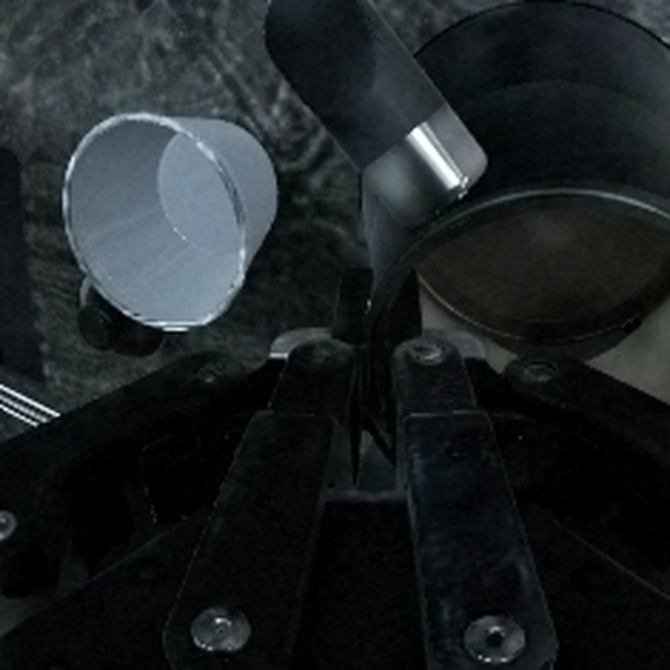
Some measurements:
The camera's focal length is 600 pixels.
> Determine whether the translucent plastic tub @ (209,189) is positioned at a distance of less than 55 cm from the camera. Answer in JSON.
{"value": true}
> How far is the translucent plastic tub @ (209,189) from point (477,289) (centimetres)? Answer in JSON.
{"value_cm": 19.2}
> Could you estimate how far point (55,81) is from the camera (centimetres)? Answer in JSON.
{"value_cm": 35.8}
